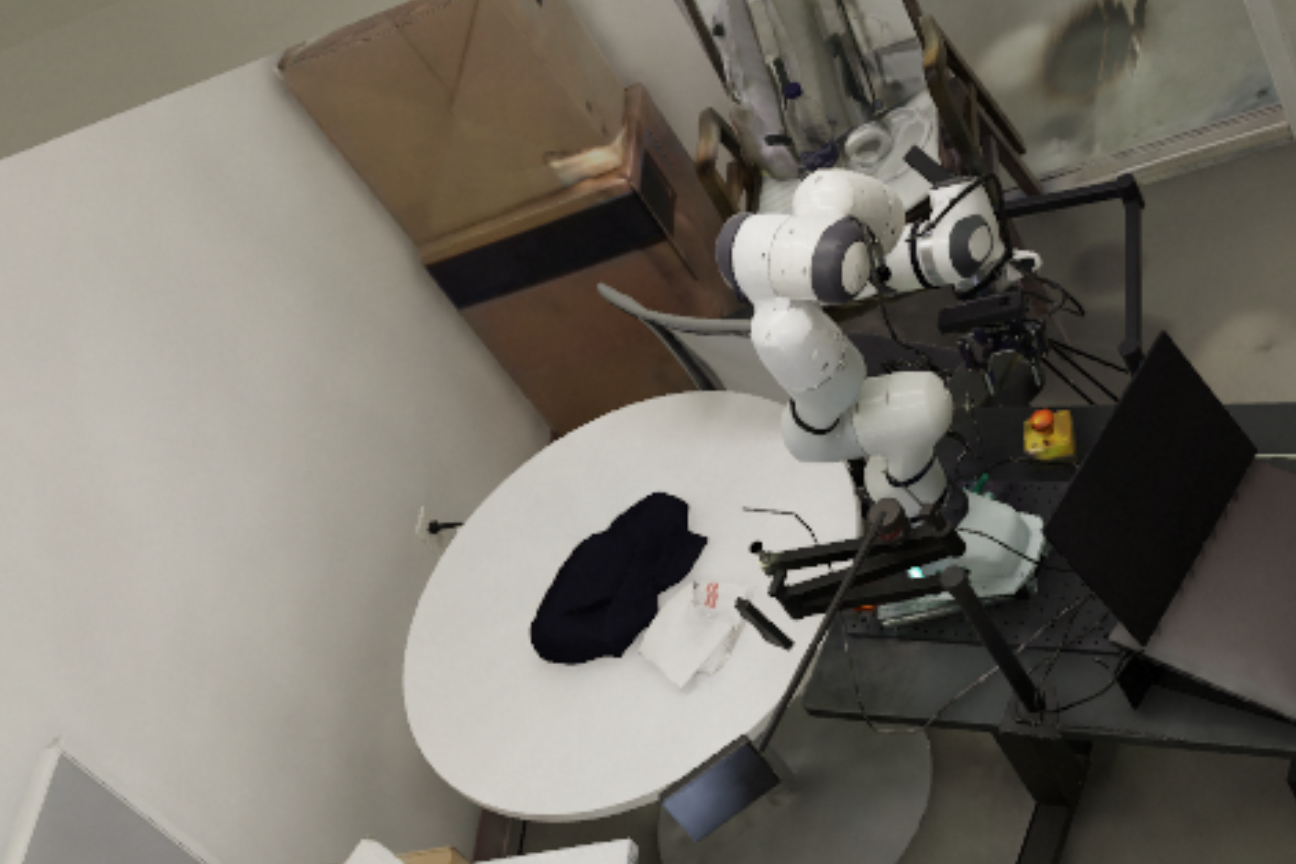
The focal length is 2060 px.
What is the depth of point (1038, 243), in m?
4.756
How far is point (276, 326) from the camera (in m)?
4.104
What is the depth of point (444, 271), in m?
4.590
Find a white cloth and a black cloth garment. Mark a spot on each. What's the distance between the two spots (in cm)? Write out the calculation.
White cloth: at (705, 623), depth ≈ 344.9 cm
Black cloth garment: at (648, 540), depth ≈ 362.5 cm
Offset in the image plane ≈ 17.1 cm
Depth offset = 362.5 − 344.9 = 17.6 cm
Distance = √(offset in the image plane² + depth offset²) = √(17.1² + 17.6²) = 24.5 cm
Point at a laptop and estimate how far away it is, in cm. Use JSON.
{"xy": [1250, 554], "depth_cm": 285.4}
